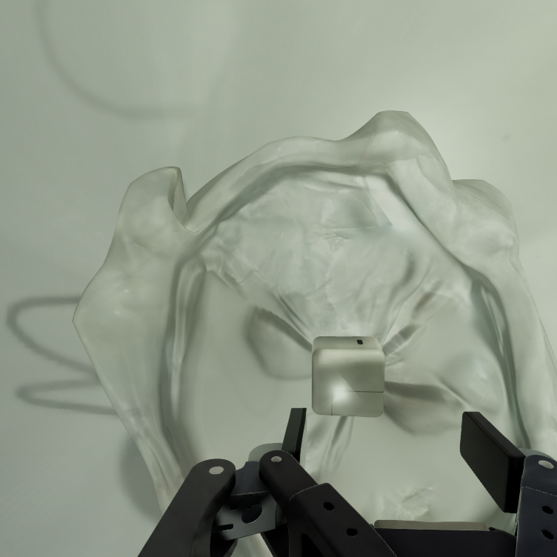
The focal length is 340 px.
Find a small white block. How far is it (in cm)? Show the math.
Position in the image: (343, 367)
Opposite edges: (348, 336), (348, 416)
Size in pixels = 416 − 336 = 80 px
Physical size ≈ 4.9 cm
Distance = focal length × physical size / size in pixels = 340 × 4.9 / 80 = 20.8 cm
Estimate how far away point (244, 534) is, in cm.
10.5
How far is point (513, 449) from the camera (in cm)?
12.2
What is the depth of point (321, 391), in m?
0.203
